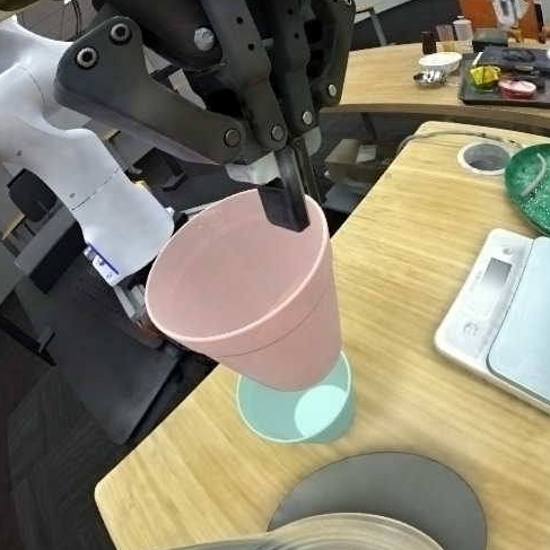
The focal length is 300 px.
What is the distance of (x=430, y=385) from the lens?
0.217 m

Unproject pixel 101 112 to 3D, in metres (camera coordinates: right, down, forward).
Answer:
(-0.045, -0.042, 0.062)

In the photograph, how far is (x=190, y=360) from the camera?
0.399 meters

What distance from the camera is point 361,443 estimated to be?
0.695 ft

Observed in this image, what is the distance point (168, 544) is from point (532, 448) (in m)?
0.315

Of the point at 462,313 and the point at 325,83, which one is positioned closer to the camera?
the point at 325,83

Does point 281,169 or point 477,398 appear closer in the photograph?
point 281,169

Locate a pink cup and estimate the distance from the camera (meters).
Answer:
(289,323), 0.093 meters

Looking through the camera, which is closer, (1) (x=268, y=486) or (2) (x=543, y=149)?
(1) (x=268, y=486)

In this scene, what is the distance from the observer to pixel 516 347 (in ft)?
0.579

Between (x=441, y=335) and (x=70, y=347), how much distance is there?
0.622 meters

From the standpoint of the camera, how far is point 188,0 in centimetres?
5.7

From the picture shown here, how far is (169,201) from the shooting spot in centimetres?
75.3

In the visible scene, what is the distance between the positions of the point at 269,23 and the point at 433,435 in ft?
0.874

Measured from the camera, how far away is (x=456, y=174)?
34.5 cm

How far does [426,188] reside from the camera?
1.166 feet

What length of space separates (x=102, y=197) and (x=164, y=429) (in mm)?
328

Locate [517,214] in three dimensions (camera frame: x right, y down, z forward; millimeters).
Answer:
(279, -61, 266)
